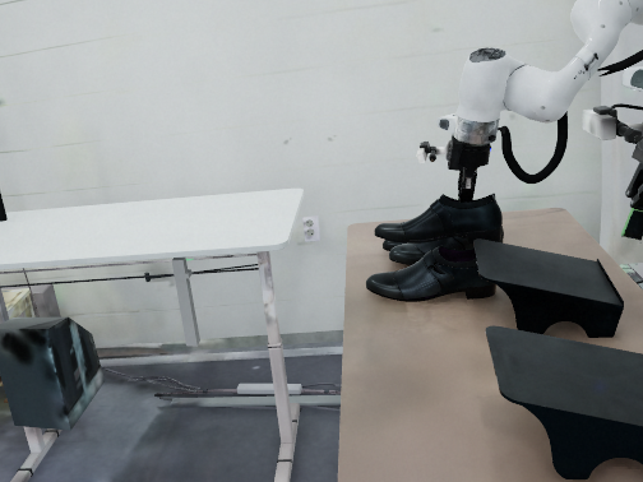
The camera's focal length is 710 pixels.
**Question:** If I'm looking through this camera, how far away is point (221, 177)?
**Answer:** about 3045 millimeters

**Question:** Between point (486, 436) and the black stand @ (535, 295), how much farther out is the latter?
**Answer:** about 240 millimeters

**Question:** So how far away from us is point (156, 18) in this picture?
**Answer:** about 2833 millimeters

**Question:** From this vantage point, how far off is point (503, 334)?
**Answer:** about 1075 millimeters

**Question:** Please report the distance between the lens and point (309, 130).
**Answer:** about 2966 millimeters

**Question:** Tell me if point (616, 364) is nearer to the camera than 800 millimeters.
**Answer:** no

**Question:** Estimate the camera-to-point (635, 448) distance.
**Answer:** about 904 millimeters

